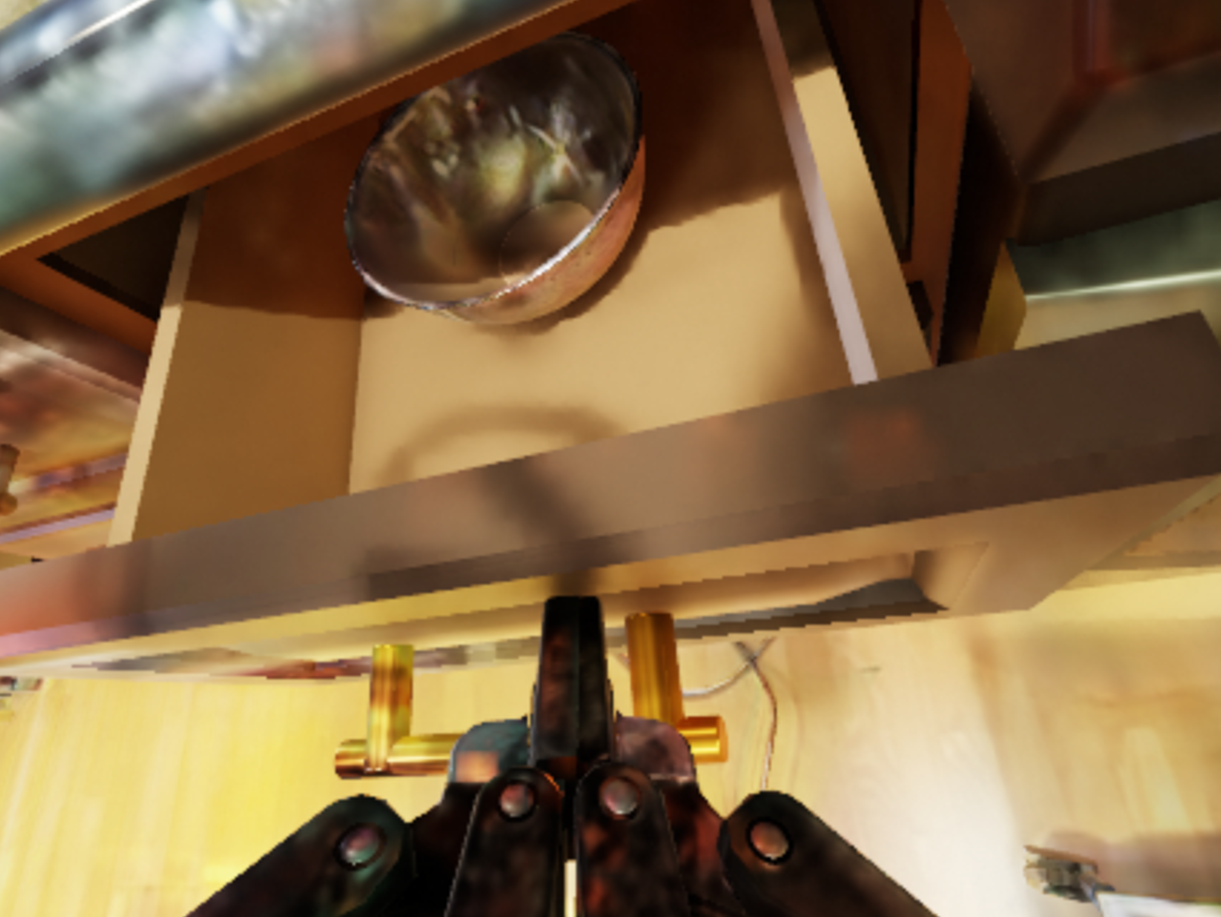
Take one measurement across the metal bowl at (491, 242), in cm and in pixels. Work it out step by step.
Real size ≈ 12.2 cm
Edges: (353, 259), (642, 135)
Size in the image = √((642 - 353)² + (259 - 135)²) = 314 px
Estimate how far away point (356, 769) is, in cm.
18.7
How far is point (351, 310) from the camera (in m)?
0.33
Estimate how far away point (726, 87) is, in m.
0.30
